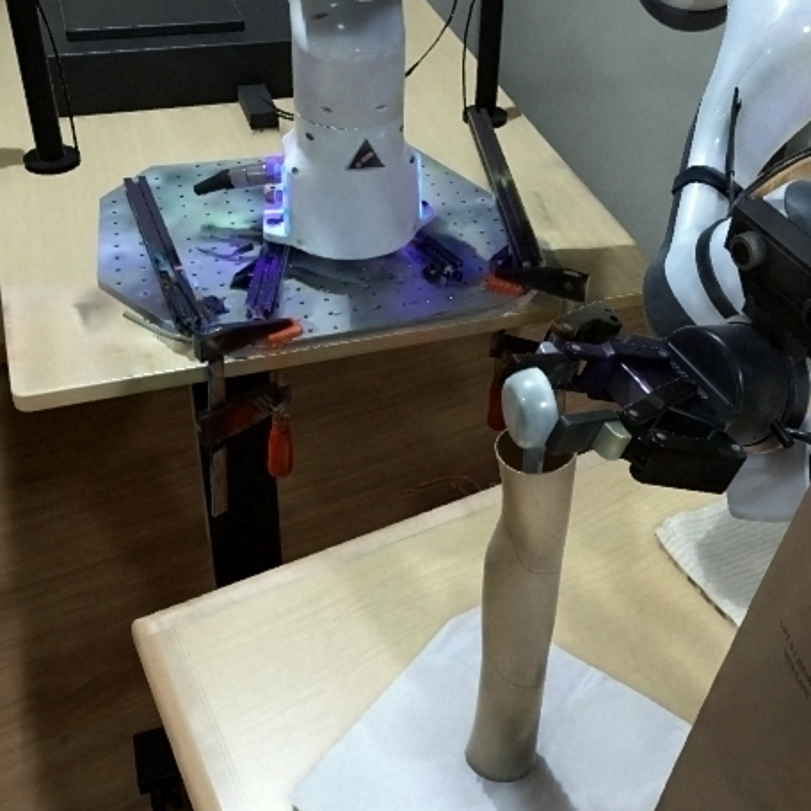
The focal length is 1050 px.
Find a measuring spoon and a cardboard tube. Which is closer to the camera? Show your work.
Measuring spoon: pixel (527, 413), depth ≈ 52.1 cm
Cardboard tube: pixel (514, 612), depth ≈ 59.5 cm
Compare the depths: 52.1 < 59.5
Answer: measuring spoon
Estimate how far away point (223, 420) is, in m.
1.03
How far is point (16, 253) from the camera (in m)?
1.14
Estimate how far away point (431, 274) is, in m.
1.14
